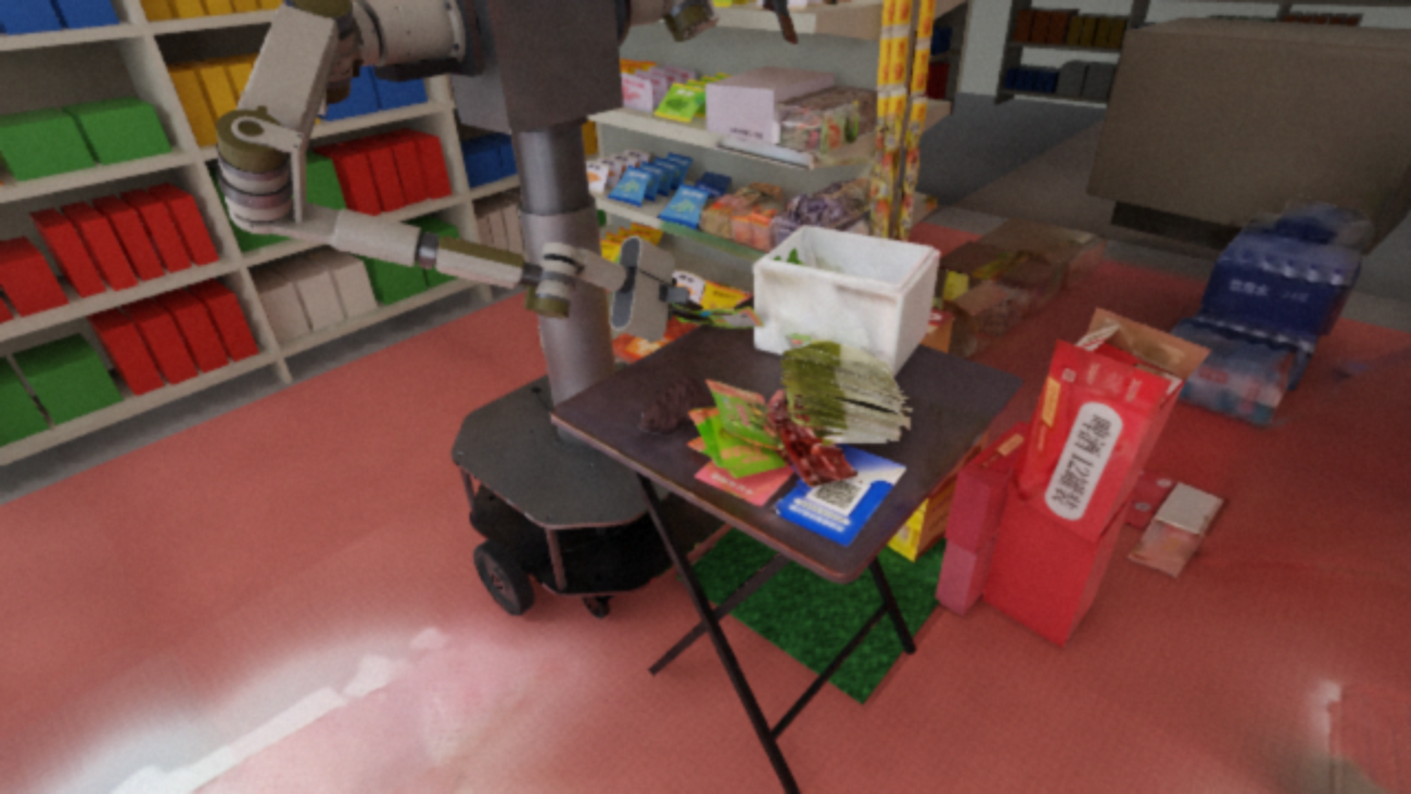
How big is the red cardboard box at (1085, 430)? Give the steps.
Physical span ~ 43.1 cm
Endpoints: (1040, 511), (1145, 324)
Span in pixels = sqrt((1145 - 1040)**2 + (511 - 324)**2) = 214 px
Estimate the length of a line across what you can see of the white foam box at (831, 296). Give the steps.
Physical span ~ 33.8 cm
Endpoints: (754, 283), (930, 314)
Span in pixels = sqrt((930 - 754)**2 + (314 - 283)**2) = 179 px
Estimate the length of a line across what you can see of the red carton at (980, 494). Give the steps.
Physical span ~ 25.8 cm
Endpoints: (965, 549), (996, 439)
Span in pixels = sqrt((996 - 965)**2 + (549 - 439)**2) = 114 px
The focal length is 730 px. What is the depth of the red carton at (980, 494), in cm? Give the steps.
Depth = focal length * physical span / span in pixels = 730 * 25.8 / 114 = 165.2 cm
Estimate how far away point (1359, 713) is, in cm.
150.8
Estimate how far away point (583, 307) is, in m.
1.547
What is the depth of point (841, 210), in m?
1.824
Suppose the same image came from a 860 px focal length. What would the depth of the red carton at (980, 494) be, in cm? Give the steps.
Depth = focal length * physical span / span in pixels = 860 * 25.8 / 114 = 194.6 cm
